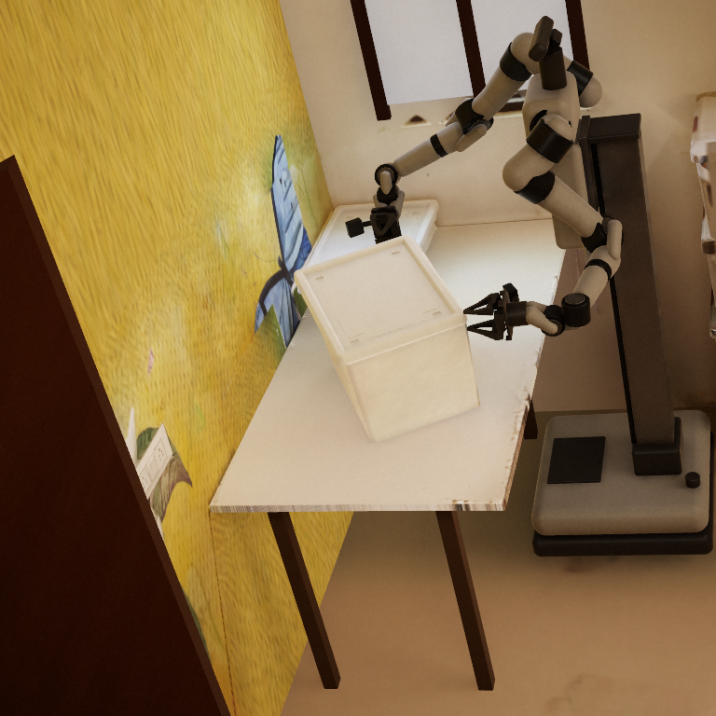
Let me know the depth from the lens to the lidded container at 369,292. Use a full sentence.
The z-distance from the camera to the lidded container at 369,292 is 3.54 metres.
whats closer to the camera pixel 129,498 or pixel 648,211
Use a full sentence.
Comparing how far pixel 129,498 and pixel 648,211 are from the camera, the nearer is pixel 129,498.
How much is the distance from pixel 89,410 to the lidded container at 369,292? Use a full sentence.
A string stretched from pixel 89,410 to the lidded container at 369,292 would measure 1.61 metres.
